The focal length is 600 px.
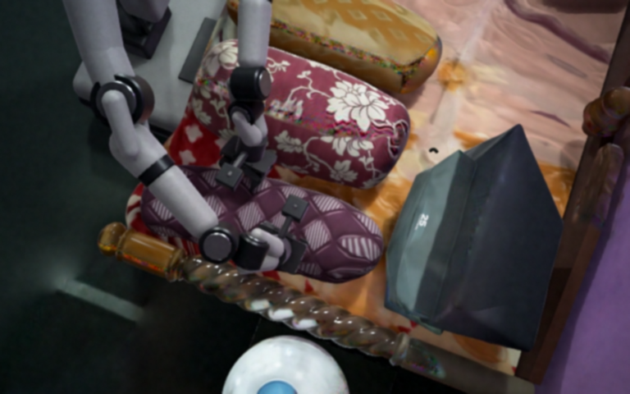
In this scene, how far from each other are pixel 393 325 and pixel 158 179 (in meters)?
0.637

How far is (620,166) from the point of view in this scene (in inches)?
48.42

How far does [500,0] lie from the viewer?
145.5cm

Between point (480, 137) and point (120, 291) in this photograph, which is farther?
point (120, 291)

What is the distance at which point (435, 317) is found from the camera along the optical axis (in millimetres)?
1082

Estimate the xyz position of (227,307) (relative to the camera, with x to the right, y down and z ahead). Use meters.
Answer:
(-0.257, 0.325, 1.760)

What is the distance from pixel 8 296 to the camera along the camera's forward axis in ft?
5.802

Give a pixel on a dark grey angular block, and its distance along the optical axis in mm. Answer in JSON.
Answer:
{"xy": [463, 259], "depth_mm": 1077}

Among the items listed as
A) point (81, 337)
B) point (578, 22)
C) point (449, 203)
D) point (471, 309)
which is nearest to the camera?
point (471, 309)

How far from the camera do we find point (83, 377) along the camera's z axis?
172.4 centimetres

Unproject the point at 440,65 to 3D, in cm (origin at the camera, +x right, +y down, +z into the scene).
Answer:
(30.3, -31.8, 144.6)

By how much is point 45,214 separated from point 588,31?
5.228 ft

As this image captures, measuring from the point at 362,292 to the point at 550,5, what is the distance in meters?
0.839

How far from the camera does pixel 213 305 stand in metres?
1.761

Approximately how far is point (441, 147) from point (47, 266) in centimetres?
120.7

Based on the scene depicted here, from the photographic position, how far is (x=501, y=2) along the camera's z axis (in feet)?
4.769

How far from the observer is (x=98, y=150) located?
6.074ft

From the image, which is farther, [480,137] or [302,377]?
[480,137]
